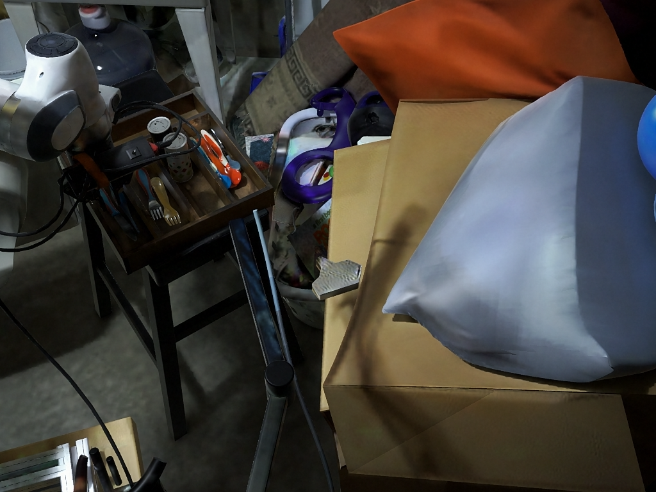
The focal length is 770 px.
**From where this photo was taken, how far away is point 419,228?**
around 108 cm

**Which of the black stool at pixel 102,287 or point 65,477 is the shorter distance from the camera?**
point 65,477

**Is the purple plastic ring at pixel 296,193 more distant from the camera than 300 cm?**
no

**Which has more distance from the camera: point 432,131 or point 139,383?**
point 139,383

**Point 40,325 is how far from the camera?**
around 201 cm

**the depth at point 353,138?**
around 183 cm

